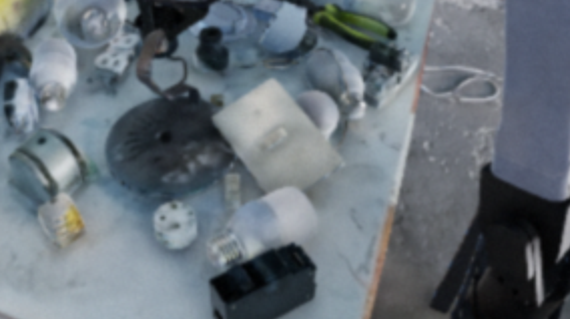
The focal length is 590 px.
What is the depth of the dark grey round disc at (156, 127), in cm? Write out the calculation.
True span ≈ 11.0 cm
Edge pixels: (107, 164), (200, 95)
Span in the image = √((200 − 107)² + (164 − 95)²) = 116 px
Distance from the camera = focal length × true span / span in the image = 590 × 11.0 / 116 = 55.9 cm
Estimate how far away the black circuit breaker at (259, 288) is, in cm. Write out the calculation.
True span ≈ 8.1 cm
Edge pixels: (212, 314), (313, 261)
Span in the image = √((313 − 212)² + (314 − 261)²) = 114 px
Distance from the camera = focal length × true span / span in the image = 590 × 8.1 / 114 = 41.9 cm
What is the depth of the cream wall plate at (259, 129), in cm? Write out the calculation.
True span ≈ 7.0 cm
Edge pixels: (244, 165), (308, 118)
Span in the image = √((308 − 244)² + (165 − 118)²) = 79 px
Distance from the camera = focal length × true span / span in the image = 590 × 7.0 / 79 = 52.3 cm
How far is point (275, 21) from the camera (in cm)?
59.8
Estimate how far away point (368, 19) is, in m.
0.674
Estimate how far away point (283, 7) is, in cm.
60.3
